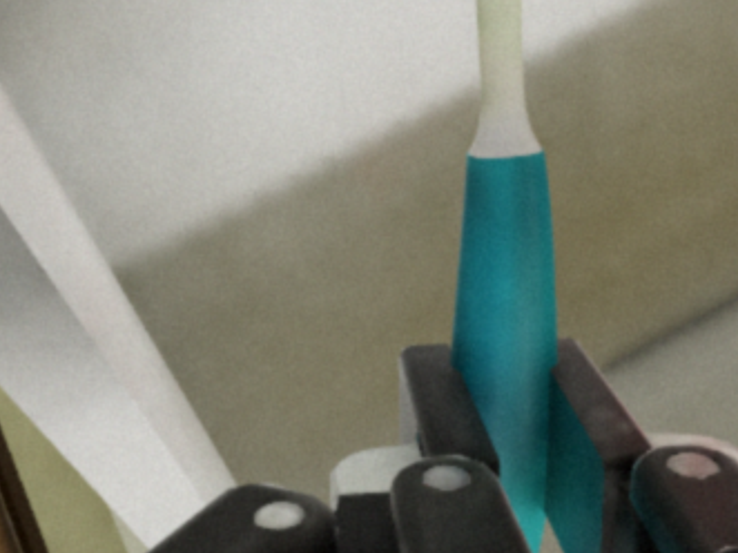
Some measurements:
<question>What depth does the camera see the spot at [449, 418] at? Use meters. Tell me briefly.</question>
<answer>About 0.149 metres from the camera.</answer>
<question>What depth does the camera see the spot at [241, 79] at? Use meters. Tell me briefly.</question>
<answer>About 0.274 metres from the camera.</answer>
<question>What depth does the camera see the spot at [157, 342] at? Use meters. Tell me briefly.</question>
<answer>About 0.349 metres from the camera.</answer>
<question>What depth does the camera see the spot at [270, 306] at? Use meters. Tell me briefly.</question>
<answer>About 0.365 metres from the camera.</answer>
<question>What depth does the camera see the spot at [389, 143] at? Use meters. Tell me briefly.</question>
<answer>About 0.327 metres from the camera.</answer>
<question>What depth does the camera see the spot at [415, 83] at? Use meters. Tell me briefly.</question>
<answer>About 0.310 metres from the camera.</answer>
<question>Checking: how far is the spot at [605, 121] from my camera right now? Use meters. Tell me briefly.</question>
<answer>0.377 metres from the camera.</answer>
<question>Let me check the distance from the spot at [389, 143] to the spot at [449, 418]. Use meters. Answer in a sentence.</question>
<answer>It's about 0.186 metres.</answer>
